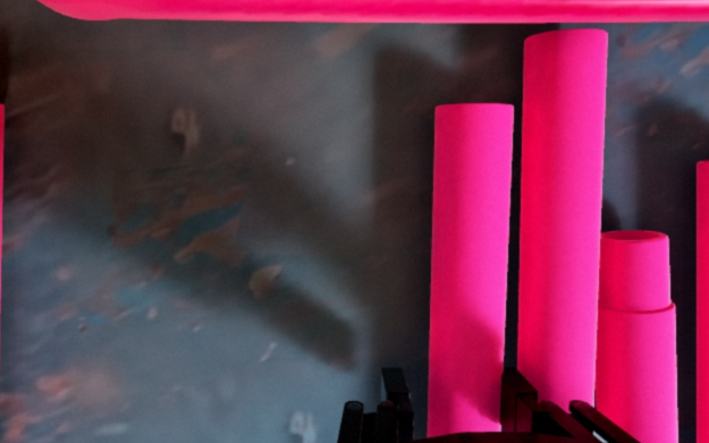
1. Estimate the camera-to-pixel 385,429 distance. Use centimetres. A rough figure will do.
16cm
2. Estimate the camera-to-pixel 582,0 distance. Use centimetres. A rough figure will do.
15cm
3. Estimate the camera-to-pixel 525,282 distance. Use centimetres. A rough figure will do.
19cm
